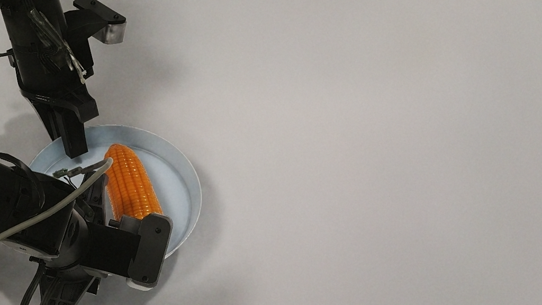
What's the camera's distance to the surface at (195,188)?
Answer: About 5.8 ft.
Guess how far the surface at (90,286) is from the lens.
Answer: About 5.3 ft.
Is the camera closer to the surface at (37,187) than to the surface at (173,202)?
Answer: Yes.
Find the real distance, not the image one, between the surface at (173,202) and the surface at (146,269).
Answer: About 0.7 ft.
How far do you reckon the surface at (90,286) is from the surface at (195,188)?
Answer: About 0.6 ft.
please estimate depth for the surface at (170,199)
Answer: About 5.8 ft.
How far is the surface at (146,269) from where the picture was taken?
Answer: About 5.2 ft.
